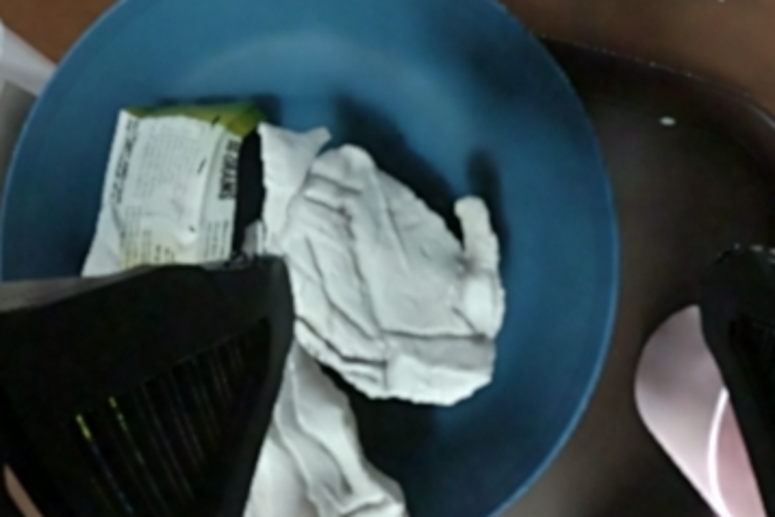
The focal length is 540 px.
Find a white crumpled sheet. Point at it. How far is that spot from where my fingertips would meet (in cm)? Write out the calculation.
Where the fingertips would meet: pixel (514, 293), depth ≈ 8.5 cm
White crumpled sheet: pixel (370, 272), depth ≈ 15.7 cm
Forward = object depth - fingertip depth = 15.7 - 8.5 = 7.2 cm
Right of the fingertips ≈ -3.7 cm
Down from the fingertips ≈ 0.7 cm
Straight-line distance = sqrt(forward^2 + right^2 + down^2) = sqrt(7.2^2 + (-3.7)^2 + 0.7^2) = 8.1 cm
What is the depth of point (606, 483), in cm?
18.8
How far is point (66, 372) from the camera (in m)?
0.03
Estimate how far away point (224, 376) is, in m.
0.07
